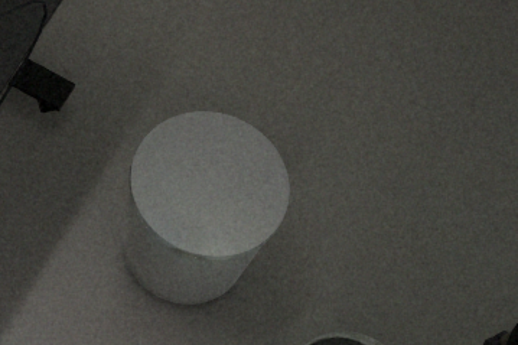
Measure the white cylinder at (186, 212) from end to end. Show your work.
Real span ≈ 42.4 cm
Edges: (135, 277), (255, 127)
Apparent span = √((255 − 135)² + (277 − 127)²) = 192 px
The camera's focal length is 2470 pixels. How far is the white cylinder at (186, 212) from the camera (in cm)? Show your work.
Distance from the camera = focal length × real span ÷ apparent span = 2470 × 42.4 ÷ 192 = 545.5 cm
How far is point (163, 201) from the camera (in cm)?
504.6
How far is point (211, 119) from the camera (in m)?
5.13
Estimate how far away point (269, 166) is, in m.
5.11
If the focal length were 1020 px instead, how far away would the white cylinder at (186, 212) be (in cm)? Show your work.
Distance from the camera = focal length × real span ÷ apparent span = 1020 × 42.4 ÷ 192 = 225.2 cm
